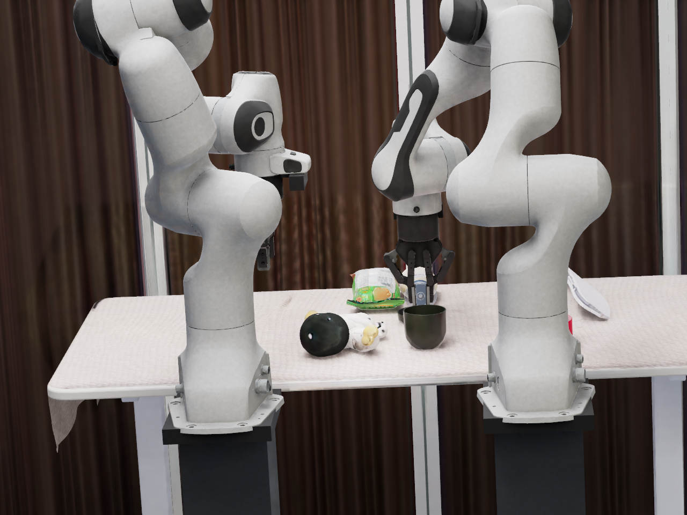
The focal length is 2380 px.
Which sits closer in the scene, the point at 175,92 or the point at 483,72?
the point at 175,92

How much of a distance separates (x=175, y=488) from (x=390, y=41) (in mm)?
1053

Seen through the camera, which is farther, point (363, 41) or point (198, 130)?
point (363, 41)

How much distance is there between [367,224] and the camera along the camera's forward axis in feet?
15.85

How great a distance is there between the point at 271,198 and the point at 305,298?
0.90 meters

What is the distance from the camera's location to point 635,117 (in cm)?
479.9

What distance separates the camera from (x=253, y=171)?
405.5 cm

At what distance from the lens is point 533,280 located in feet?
12.14

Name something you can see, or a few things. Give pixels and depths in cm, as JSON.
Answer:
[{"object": "white flat panel", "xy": [582, 293], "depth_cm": 432.3}, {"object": "black cup", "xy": [433, 326], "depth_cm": 412.8}, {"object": "snack bag", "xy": [377, 294], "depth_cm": 442.2}]

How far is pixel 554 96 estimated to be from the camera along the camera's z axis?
372.3cm

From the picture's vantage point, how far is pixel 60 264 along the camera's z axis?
480.9cm

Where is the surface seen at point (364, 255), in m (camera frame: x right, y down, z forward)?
(0.042, -0.005, 4.844)

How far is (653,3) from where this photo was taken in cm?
474.8

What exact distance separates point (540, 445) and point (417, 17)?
1.24 meters

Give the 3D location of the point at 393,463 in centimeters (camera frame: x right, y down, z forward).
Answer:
(10.5, 43.0, 494.7)

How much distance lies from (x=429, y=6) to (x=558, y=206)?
114.5 cm

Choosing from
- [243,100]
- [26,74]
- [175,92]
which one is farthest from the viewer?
[26,74]

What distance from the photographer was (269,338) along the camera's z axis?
4.28 meters
